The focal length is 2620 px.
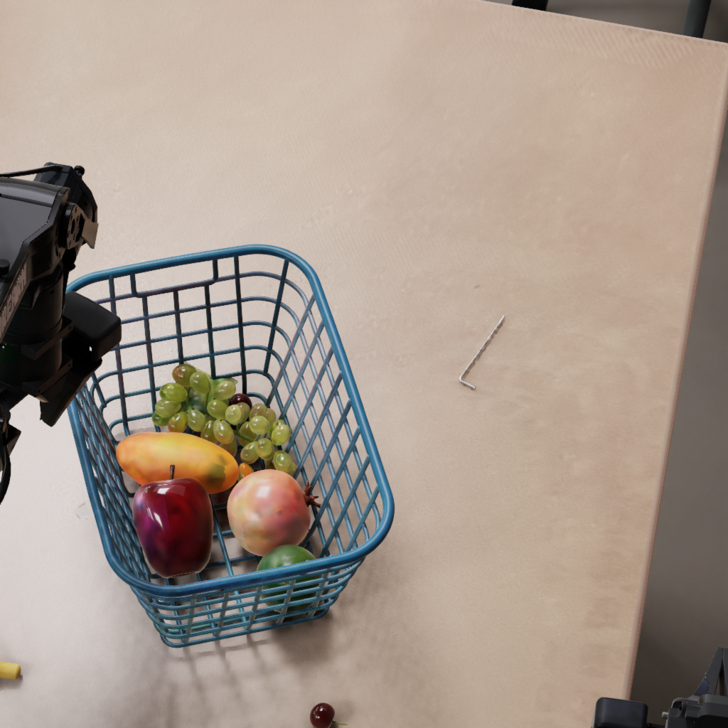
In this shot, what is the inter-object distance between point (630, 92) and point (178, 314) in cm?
61.8

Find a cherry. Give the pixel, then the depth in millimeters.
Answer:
(322,718), 2214 millimeters

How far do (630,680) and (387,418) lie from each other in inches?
13.64

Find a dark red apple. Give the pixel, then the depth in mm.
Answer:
(178, 542), 2269 mm

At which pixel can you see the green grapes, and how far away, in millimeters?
(178,407), 2369 millimeters

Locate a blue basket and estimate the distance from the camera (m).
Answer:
(101,459), 2.244 m

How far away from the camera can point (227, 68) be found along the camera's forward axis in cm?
270.2

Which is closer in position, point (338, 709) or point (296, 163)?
point (338, 709)

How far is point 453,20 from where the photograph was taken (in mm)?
2761

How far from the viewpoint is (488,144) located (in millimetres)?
2655

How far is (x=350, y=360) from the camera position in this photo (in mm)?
2477

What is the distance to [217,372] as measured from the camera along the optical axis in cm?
246.0

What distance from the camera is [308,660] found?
2273 mm

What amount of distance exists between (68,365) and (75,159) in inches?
22.44

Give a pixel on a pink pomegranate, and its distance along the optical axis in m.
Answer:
[261,510], 2.276 m

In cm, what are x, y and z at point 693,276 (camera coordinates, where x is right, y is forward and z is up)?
(32.3, 256.2, 8.6)

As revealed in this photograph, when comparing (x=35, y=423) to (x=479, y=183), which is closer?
(x=35, y=423)

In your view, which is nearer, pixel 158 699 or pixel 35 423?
pixel 158 699

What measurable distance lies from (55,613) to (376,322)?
0.440 meters

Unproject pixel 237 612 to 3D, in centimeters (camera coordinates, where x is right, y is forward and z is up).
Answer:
(-11.2, 229.9, -21.8)

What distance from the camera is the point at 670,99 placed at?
8.878 feet

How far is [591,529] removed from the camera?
2371 millimetres
